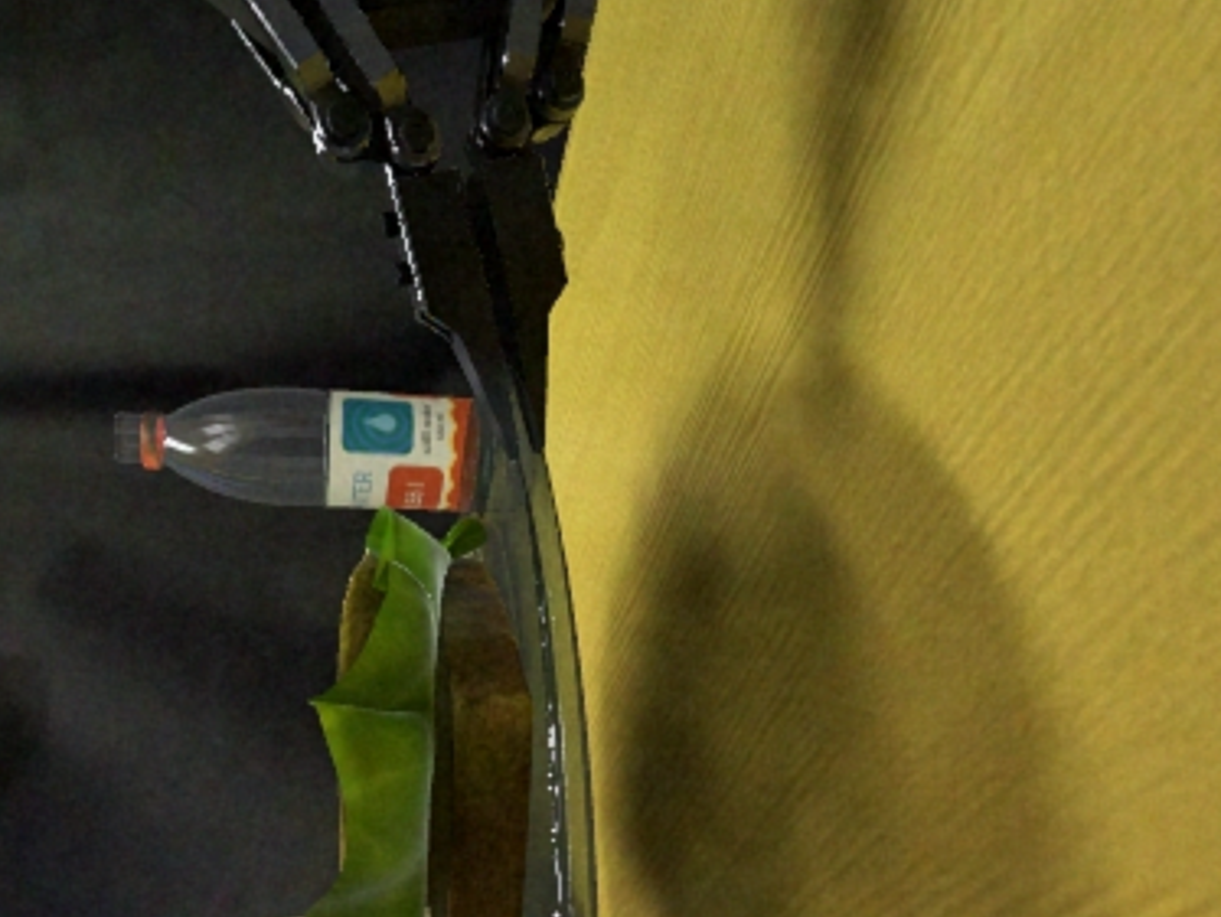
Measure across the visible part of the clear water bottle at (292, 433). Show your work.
True size ~ 6.3 cm
Edges: (290, 505), (294, 389)
Apparent size = sqrt((294 - 290)**2 + (505 - 389)**2) = 116 px
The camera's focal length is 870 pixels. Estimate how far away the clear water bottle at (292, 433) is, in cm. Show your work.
Distance = focal length * true size / apparent size = 870 * 6.3 / 116 = 47.2 cm
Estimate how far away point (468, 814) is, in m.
0.18
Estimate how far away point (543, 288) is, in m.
0.18
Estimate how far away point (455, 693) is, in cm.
17.9
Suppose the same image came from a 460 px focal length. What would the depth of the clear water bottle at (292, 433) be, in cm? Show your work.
Distance = focal length * true size / apparent size = 460 * 6.3 / 116 = 25.0 cm
